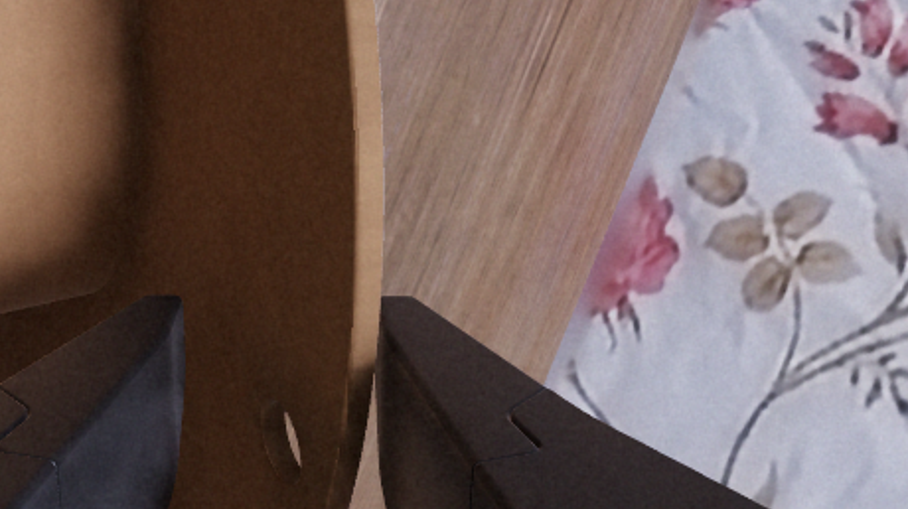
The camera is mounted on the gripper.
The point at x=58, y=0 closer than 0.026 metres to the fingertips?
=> No.
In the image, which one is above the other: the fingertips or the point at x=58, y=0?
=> The point at x=58, y=0.
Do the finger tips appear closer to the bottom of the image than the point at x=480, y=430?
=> No.
